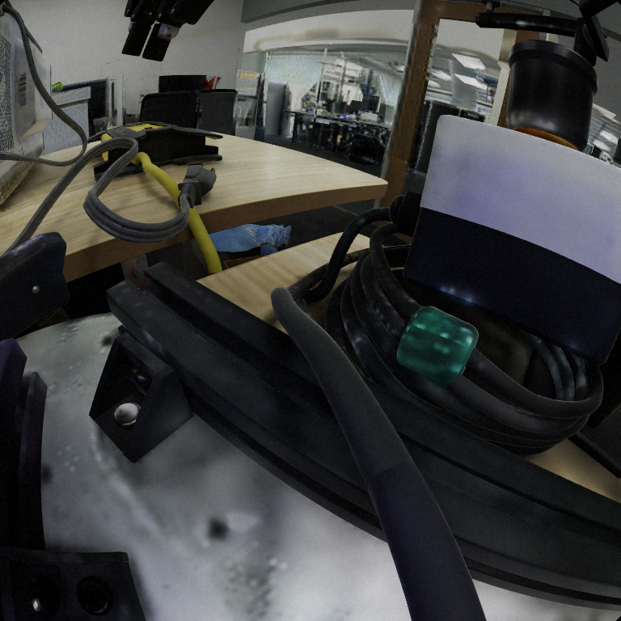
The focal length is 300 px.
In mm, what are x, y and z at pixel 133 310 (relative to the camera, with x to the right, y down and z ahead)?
(-51, 0, 77)

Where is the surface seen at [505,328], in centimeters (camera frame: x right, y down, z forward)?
(11.6, 1.1, 15.3)

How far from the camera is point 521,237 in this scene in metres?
0.07

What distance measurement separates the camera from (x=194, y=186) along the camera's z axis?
19.7cm

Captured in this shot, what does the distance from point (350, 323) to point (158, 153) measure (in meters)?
0.33

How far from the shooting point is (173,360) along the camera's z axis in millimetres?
67

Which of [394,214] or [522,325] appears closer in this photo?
[522,325]

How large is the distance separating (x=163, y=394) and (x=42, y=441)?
0.175ft

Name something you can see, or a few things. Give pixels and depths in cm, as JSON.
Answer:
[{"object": "grey plug", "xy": [205, 180], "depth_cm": 20.7}, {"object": "emergency stop button box", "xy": [526, 222], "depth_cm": 6.5}, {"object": "grey power cord", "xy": [144, 237], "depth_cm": 11.5}, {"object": "yellow power strip cable", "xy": [194, 216], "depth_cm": 19.4}]

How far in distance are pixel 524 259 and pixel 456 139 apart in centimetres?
4.0

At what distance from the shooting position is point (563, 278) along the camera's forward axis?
2.43 inches

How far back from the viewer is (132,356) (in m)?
0.07

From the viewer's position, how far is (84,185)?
0.806 ft

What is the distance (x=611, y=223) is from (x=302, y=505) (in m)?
0.11

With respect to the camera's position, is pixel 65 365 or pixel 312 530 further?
pixel 65 365

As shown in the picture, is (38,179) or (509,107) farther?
(38,179)

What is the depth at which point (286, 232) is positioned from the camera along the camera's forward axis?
1.67 meters

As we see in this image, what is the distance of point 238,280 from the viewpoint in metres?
0.16
